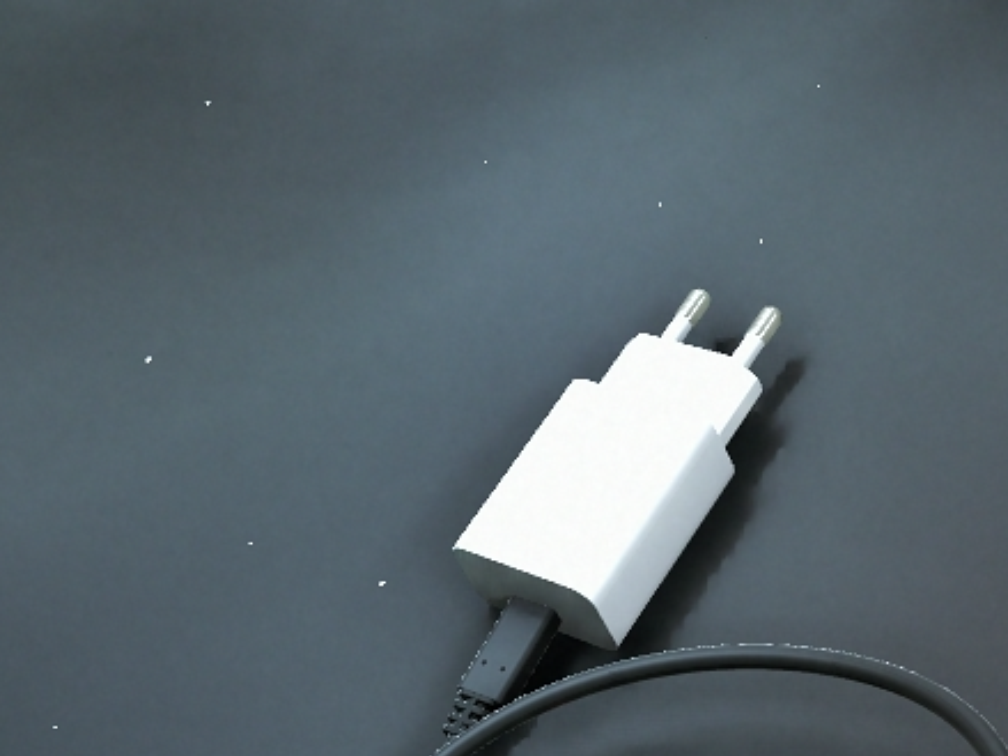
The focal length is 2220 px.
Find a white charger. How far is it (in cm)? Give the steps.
Position in the image: (660, 449)
Edge pixels: (556, 404), (710, 507)
Apparent span = sqrt((710 - 556)**2 + (507 - 404)**2) = 185 px
Real span ~ 4.0 cm
Distance = focal length * real span / apparent span = 2220 * 4.0 / 185 = 48.0 cm
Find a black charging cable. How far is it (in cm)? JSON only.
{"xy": [492, 715], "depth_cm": 43.2}
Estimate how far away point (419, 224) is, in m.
0.567
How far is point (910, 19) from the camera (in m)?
0.545
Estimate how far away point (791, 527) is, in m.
0.458
